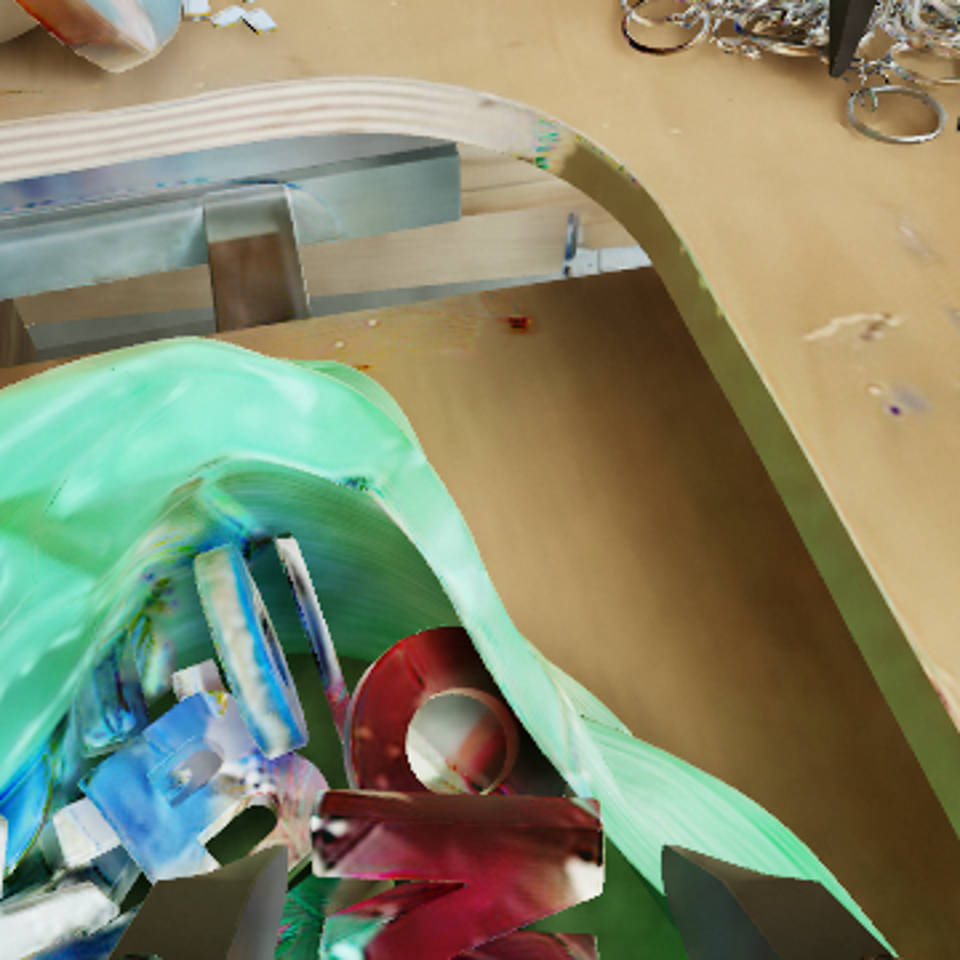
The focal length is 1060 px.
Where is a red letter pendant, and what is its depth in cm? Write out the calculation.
Location: (481, 900)
Opposite edges: (317, 874), (602, 874)
Span in pixels = 602 - 317 = 285 px
True span: about 4.7 cm
Distance from the camera = focal length * true span / span in pixels = 1060 * 4.7 / 285 = 17.5 cm
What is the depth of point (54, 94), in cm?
30.3
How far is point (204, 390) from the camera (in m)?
0.19
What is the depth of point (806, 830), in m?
0.22
